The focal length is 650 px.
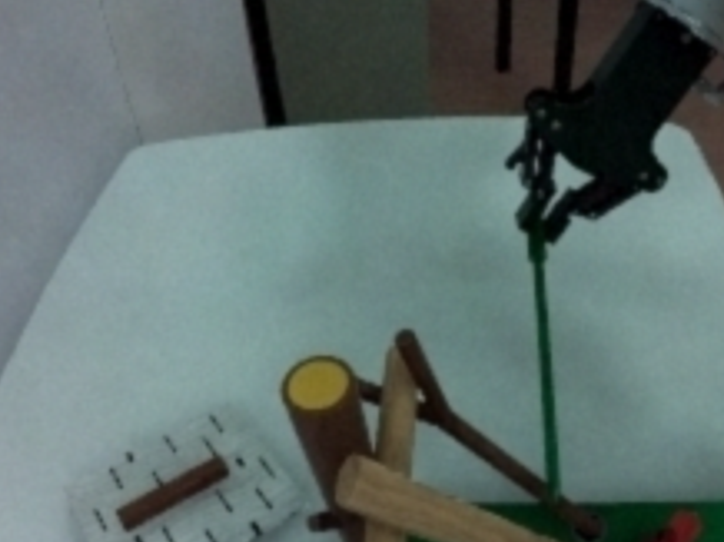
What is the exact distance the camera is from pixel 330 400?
0.635 ft

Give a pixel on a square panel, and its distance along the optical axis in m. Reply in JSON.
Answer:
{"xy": [220, 483], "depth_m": 0.354}

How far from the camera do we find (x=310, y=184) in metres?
0.585

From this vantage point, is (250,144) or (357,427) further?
(250,144)

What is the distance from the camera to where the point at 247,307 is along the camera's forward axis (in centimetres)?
47.6

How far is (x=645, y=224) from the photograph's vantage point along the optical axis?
19.35 inches

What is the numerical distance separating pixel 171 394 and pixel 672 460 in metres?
0.325

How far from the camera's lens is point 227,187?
60.3 centimetres

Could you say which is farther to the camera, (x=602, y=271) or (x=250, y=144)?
(x=250, y=144)

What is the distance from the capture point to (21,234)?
507 millimetres

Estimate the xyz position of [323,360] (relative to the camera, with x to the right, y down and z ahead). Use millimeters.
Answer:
(-12, 28, 206)

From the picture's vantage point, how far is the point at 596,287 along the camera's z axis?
0.444 metres

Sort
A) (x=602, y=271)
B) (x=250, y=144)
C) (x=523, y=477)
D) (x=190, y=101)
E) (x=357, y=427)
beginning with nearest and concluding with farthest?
(x=357, y=427)
(x=523, y=477)
(x=602, y=271)
(x=250, y=144)
(x=190, y=101)

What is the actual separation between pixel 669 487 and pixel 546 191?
0.601 feet

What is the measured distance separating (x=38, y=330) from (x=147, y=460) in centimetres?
20.5

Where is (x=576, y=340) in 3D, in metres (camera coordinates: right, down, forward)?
(0.141, 0.044, 0.409)

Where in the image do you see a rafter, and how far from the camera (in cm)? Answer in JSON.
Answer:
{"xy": [390, 493], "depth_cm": 18.8}

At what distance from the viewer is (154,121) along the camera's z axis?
2.470 feet

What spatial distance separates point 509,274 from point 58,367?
0.349 meters

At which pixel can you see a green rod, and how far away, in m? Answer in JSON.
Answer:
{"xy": [549, 477], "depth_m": 0.250}

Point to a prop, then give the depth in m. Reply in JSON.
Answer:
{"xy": [436, 400], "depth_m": 0.244}
